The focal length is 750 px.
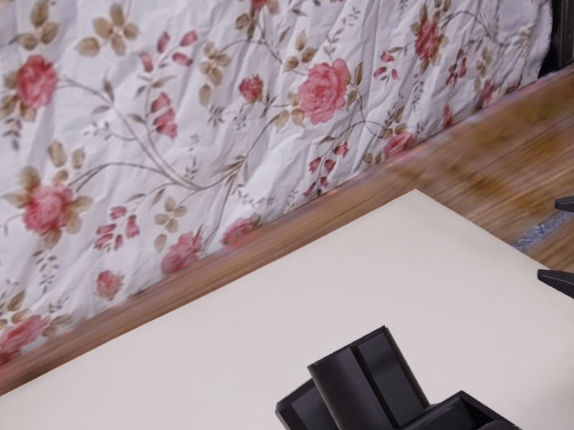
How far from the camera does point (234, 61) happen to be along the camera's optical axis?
84.5cm

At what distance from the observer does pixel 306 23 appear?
910 millimetres

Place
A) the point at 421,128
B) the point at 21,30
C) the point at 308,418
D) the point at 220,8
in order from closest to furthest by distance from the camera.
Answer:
the point at 308,418
the point at 21,30
the point at 220,8
the point at 421,128

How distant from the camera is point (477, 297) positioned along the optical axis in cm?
81.1

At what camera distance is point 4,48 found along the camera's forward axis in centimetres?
65.4

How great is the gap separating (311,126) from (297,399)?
50.2 centimetres

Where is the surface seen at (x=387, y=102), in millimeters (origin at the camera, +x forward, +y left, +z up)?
(1057, -143, 159)

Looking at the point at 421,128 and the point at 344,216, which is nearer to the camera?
the point at 344,216

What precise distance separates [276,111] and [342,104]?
0.100m

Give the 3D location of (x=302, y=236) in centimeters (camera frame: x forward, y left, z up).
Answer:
(95.8, -1.9, -2.8)

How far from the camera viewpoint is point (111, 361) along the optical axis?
31.14 inches

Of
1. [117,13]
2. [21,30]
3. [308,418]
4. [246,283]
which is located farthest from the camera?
[246,283]

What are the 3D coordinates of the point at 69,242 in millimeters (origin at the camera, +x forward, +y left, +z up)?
(791, 231, -29)

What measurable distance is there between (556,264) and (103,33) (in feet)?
1.830

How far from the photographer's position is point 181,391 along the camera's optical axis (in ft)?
2.444

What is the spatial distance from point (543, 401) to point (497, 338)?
3.47 inches

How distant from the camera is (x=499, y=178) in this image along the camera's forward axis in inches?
40.01

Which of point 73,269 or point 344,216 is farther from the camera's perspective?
point 344,216

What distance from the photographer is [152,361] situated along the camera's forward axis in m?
0.784

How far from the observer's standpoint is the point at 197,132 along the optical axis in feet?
2.773

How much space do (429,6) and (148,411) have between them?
2.175ft

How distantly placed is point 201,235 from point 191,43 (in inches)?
9.90

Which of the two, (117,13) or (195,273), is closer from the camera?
(117,13)
